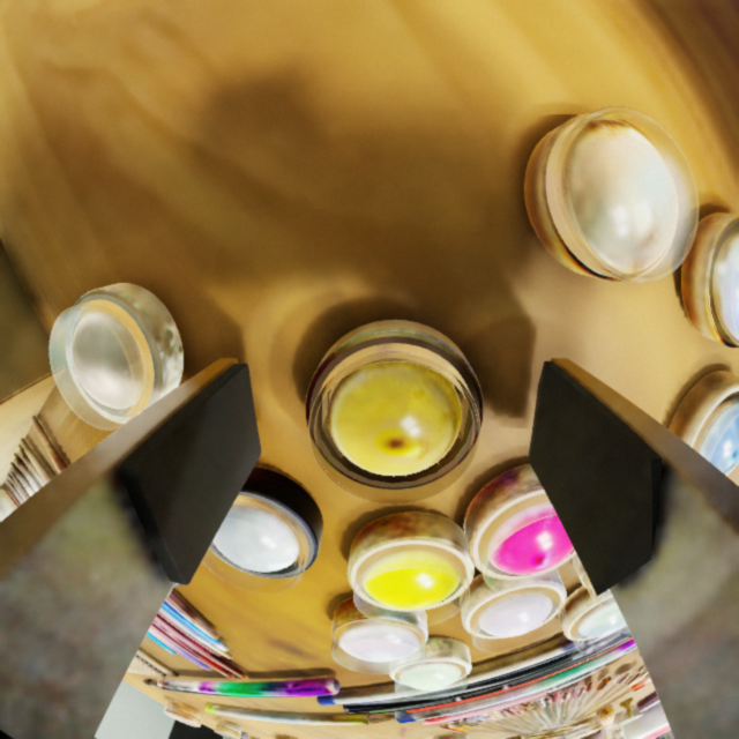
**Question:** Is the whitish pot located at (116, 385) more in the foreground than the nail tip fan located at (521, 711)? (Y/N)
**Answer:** Y

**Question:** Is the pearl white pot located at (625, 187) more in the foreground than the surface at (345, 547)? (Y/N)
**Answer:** Y

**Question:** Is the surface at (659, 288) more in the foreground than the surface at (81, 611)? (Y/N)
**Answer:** N

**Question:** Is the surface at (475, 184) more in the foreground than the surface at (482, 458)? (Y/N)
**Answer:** Y

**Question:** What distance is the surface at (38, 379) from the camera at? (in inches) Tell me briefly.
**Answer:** From the lens, the surface at (38, 379) is about 3.1 inches away.

